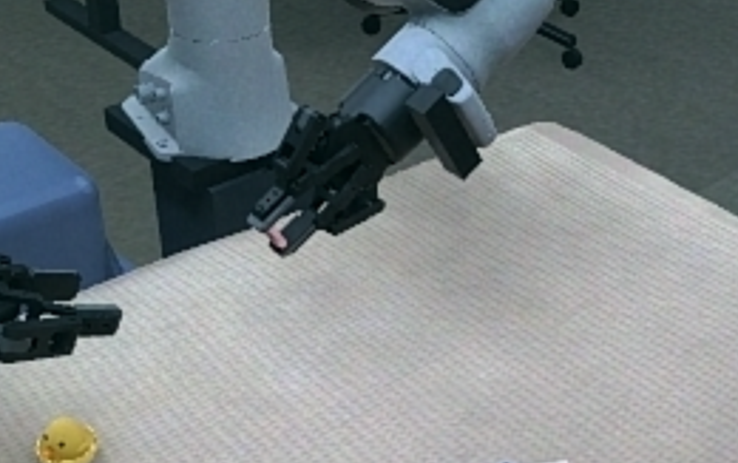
Pick the farther one: the point at (421, 97) or the point at (262, 146). The point at (262, 146) is further.
Which has more distance from the camera: the point at (242, 75) or the point at (313, 214)? The point at (242, 75) is further away.
Give me the depth of the point at (364, 174). It's 1.09 metres away.
What distance separates the point at (421, 97) from the point at (222, 80)? Approximately 0.44 metres.
What is the distance between the point at (364, 174) and the point at (262, 146), measured point to point? I'd say 0.40 metres.
Estimate the distance between the camera and the point at (222, 80). It's about 1.42 metres away.
What depth would a depth sensor at the camera report for the point at (109, 265)? It's about 1.50 metres away.
For the log: distance between the point at (109, 265) and the point at (313, 214)? Close to 0.47 metres.
